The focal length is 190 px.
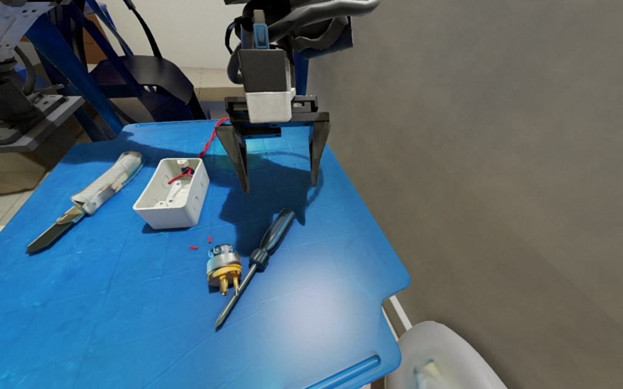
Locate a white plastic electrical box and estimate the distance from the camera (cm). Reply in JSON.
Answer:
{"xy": [184, 210], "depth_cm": 24.1}

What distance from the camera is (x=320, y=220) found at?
298 mm

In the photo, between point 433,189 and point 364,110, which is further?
point 364,110

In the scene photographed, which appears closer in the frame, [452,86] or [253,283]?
[253,283]

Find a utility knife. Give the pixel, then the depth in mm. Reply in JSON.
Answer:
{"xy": [116, 182], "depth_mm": 289}

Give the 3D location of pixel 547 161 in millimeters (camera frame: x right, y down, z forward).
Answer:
(332, -46, 266)

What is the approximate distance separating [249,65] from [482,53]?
40.5cm

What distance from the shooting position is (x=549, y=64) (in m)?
0.25

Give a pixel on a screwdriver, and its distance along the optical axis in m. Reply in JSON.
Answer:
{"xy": [282, 227], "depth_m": 0.259}

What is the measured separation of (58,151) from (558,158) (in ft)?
3.05

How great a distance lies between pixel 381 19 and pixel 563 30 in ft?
1.27

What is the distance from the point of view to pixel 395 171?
53.9 centimetres

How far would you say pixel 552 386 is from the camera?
0.30m

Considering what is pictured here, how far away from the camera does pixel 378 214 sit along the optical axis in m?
0.65

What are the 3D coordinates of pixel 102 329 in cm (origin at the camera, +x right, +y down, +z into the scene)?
(-20.4, 13.1, 18.4)

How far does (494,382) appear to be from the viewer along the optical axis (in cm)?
33.1

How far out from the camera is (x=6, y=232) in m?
0.24

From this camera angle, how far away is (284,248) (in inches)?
10.23

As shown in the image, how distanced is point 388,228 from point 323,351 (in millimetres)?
482

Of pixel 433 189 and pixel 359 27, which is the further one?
pixel 359 27
